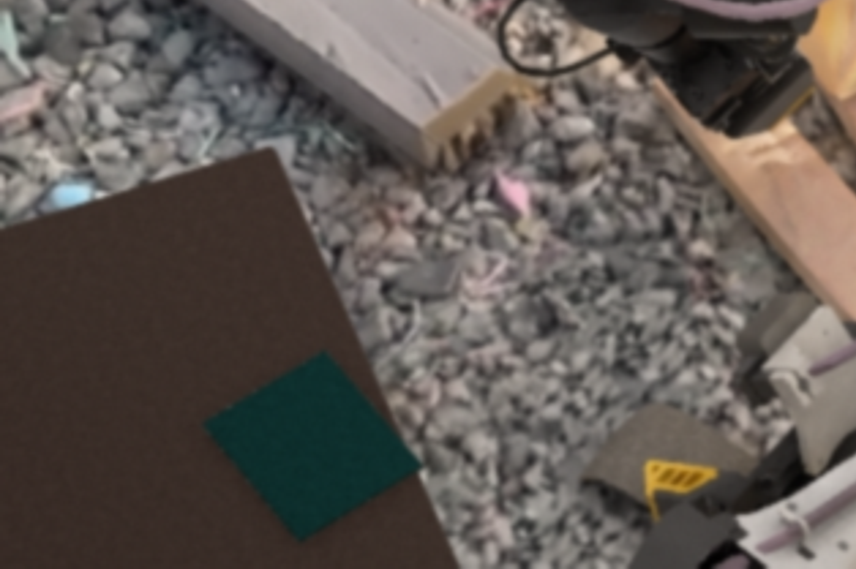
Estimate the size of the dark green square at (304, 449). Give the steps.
Actual size ~ 7.0 cm
Endpoints: (256, 490), (367, 399)
Apparent size = sqrt((367 - 256)**2 + (490 - 399)**2) = 144 px
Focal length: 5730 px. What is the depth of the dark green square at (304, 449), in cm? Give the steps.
Distance = focal length * actual size / apparent size = 5730 * 7.0 / 144 = 278.5 cm
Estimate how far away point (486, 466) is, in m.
3.056
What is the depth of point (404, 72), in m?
3.172
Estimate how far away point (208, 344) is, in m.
2.699
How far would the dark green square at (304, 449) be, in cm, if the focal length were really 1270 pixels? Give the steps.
Distance = focal length * actual size / apparent size = 1270 * 7.0 / 144 = 61.7 cm
